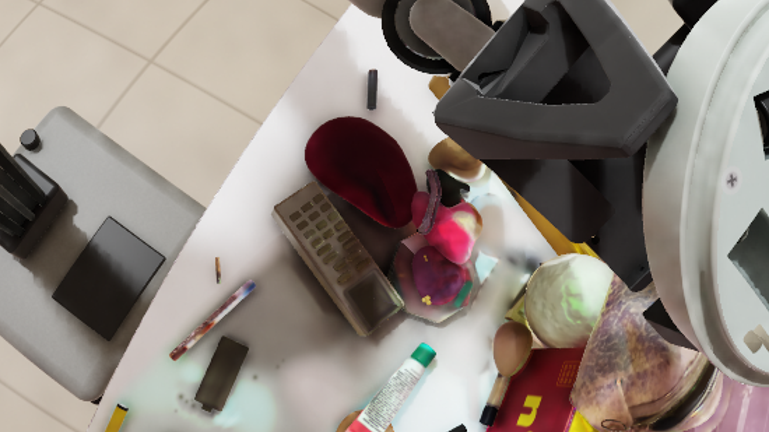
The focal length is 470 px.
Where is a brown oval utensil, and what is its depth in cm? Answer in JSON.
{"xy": [513, 347], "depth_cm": 42.0}
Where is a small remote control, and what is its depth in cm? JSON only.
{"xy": [360, 283], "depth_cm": 39.6}
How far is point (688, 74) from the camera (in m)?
0.062
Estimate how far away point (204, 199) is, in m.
1.111
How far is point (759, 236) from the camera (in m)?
0.069
